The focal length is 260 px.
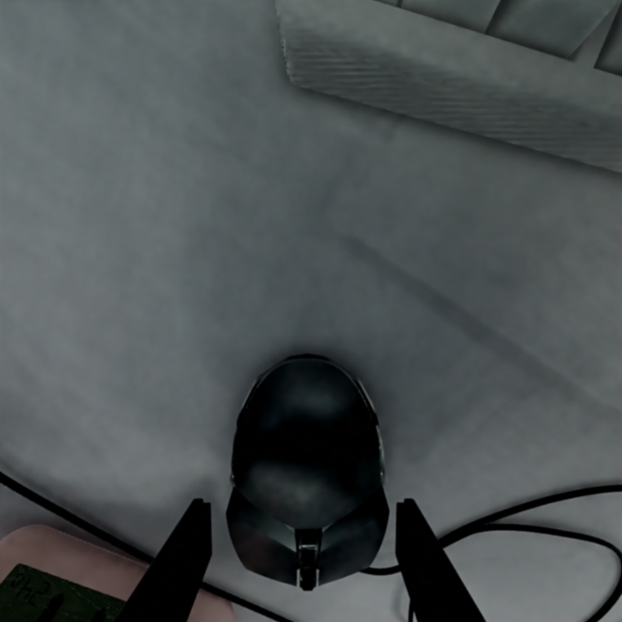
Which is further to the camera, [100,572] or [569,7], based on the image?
[100,572]

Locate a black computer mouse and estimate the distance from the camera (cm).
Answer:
(334, 490), 8.9 cm

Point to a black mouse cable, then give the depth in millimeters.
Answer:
[449,540], 140 millimeters

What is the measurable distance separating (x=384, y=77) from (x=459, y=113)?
0.03 m

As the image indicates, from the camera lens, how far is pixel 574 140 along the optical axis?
72mm

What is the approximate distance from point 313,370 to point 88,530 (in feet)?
0.51

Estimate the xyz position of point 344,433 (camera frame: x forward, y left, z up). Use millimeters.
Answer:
(90, -12, -43)

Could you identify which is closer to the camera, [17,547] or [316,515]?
[316,515]

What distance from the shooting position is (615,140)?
6.8cm

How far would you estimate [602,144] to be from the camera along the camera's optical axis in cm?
7.1

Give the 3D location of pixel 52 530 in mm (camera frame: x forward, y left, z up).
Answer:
(135, 138, -118)

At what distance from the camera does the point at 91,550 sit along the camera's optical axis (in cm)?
13.8

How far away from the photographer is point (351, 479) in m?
0.09

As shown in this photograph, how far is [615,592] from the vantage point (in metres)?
0.16

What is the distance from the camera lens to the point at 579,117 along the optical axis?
62mm

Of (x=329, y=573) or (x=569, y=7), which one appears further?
(x=329, y=573)

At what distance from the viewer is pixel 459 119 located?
0.07 meters

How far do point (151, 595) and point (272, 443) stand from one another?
4.7cm

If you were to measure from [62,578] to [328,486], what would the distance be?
15.2 centimetres
